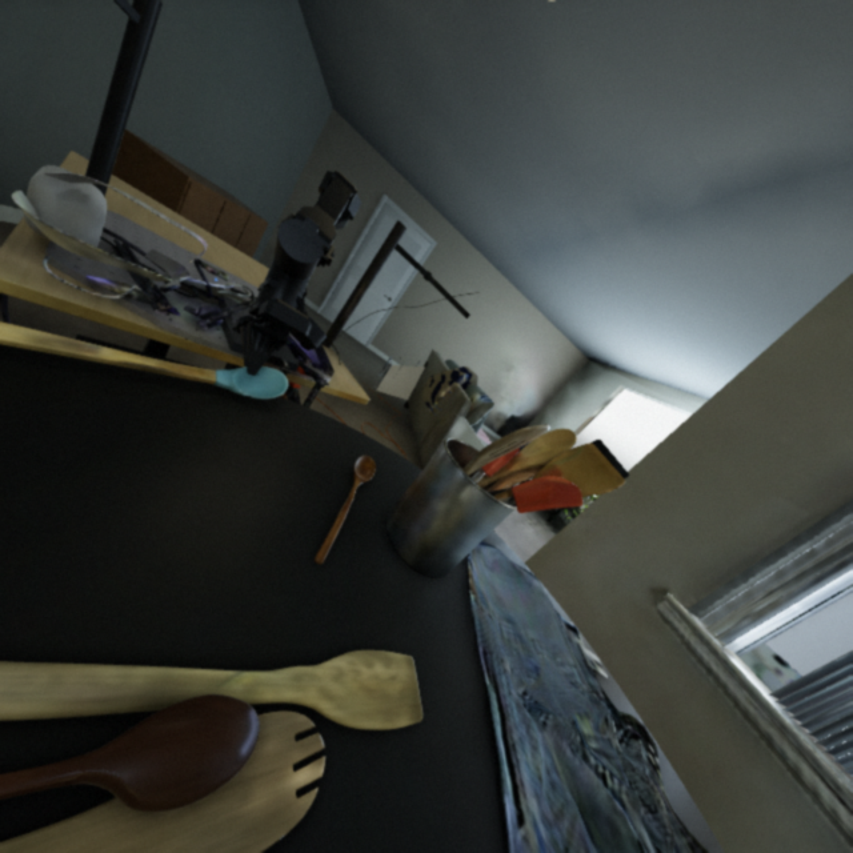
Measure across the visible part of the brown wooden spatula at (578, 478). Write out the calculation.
True size ≈ 7.3 cm
Edges: (558, 456), (592, 495)
Size in the image = √((592 - 558)² + (495 - 456)²) = 52 px
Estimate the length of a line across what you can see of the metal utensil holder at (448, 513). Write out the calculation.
True size ≈ 12.2 cm
Edges: (415, 479), (477, 544)
Size in the image = √((477 - 415)² + (544 - 479)²) = 90 px
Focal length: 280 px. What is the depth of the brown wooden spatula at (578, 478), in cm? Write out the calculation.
Depth = focal length × true size / size in the image = 280 × 7.3 / 52 = 39.3 cm
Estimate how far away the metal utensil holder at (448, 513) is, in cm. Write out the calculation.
Depth = focal length × true size / size in the image = 280 × 12.2 / 90 = 38.0 cm
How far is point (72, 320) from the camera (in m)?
1.373
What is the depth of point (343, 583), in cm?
31.2
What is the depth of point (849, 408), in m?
0.652
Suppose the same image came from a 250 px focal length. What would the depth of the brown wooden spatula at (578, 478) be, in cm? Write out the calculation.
Depth = focal length × true size / size in the image = 250 × 7.3 / 52 = 35.1 cm
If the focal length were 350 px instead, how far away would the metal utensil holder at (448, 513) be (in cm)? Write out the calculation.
Depth = focal length × true size / size in the image = 350 × 12.2 / 90 = 47.4 cm
